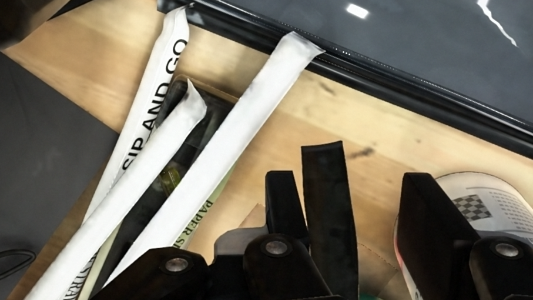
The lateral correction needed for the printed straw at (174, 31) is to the left.
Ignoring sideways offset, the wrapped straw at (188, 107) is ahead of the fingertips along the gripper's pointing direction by 15.0 cm.
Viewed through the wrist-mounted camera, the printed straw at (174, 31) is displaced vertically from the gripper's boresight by 1.1 cm up.
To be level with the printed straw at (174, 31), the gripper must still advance 16.8 cm.
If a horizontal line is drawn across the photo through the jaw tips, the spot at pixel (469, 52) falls above it.
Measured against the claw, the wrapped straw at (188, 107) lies left.
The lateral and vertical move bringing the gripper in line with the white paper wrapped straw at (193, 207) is 4.6 cm to the left and 7.6 cm down.
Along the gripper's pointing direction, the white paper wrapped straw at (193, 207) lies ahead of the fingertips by 15.4 cm.
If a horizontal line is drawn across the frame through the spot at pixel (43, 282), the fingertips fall above it.
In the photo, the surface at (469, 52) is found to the right of the gripper.
